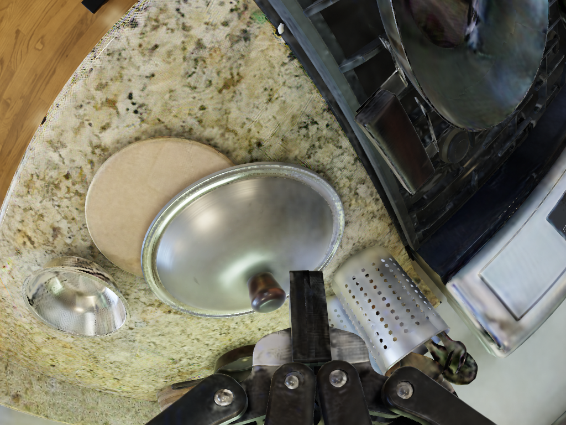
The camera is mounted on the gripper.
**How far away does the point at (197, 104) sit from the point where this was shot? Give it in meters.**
0.215 m

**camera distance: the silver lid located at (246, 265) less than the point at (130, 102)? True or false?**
false

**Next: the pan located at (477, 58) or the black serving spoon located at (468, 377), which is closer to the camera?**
the pan

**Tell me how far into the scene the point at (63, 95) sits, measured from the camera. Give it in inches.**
6.4 in

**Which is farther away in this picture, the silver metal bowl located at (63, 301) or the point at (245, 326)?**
the point at (245, 326)

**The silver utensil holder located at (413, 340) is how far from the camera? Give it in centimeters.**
29.9 cm

